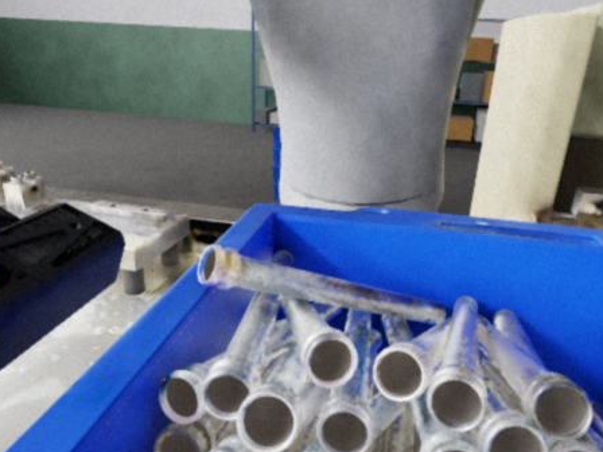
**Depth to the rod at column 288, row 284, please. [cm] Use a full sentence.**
The z-distance from the camera to the rod at column 288, row 284 is 17.6 cm.

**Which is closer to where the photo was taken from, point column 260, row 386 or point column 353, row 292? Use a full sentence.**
Of point column 260, row 386 and point column 353, row 292, the lower depth value goes to point column 260, row 386.

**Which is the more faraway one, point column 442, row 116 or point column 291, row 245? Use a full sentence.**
Looking at point column 442, row 116 and point column 291, row 245, the one further back is point column 442, row 116.

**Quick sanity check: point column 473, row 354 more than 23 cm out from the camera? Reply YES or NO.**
NO

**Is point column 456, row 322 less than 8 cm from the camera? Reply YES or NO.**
NO

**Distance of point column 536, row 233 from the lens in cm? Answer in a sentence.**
The distance from the camera to point column 536, row 233 comes out to 22.7 cm.

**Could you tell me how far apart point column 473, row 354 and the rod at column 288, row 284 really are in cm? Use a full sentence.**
Going straight from point column 473, row 354 to the rod at column 288, row 284 covers 6.9 cm.

